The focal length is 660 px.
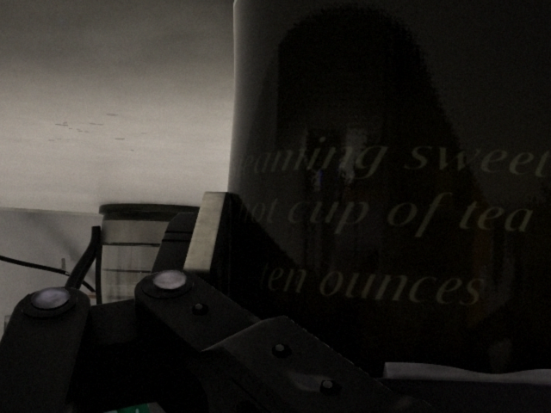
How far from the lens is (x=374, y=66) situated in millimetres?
120

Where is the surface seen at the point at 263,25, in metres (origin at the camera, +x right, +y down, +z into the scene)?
(-0.003, -0.038, 0.136)

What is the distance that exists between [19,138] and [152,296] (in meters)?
0.298

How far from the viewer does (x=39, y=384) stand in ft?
0.291

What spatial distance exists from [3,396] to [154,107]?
0.209 m

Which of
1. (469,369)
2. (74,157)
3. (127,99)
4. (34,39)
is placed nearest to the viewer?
(469,369)

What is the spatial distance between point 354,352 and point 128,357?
1.54 inches

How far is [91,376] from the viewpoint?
107 millimetres

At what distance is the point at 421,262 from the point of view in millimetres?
115

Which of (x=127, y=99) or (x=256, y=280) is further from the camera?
(x=127, y=99)

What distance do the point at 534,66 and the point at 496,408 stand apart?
63mm

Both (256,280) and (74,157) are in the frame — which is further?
(74,157)

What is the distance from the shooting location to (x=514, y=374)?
3.80 inches

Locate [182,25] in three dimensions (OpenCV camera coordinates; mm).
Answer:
(-25, -50, 180)

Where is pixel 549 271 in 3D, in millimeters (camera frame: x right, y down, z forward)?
(49, 12, 118)

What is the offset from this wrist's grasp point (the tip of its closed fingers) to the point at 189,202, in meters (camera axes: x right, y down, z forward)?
(-0.138, -0.005, 0.641)

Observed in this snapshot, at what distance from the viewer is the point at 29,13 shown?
0.174 m

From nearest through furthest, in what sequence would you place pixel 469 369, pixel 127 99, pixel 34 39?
pixel 469 369, pixel 34 39, pixel 127 99

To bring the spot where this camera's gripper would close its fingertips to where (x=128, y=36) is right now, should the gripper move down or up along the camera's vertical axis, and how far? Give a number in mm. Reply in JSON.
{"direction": "up", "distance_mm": 50}

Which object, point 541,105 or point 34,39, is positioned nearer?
point 541,105

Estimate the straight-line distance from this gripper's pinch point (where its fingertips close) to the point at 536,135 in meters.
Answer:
0.054

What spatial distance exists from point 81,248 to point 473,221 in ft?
3.399

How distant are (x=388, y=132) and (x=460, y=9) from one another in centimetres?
2.5

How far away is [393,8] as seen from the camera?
0.390 ft

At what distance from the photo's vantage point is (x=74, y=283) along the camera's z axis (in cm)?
87.0

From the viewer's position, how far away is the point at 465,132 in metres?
0.116

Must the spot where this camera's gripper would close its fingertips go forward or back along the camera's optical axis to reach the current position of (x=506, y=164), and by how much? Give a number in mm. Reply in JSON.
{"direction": "back", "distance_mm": 52}
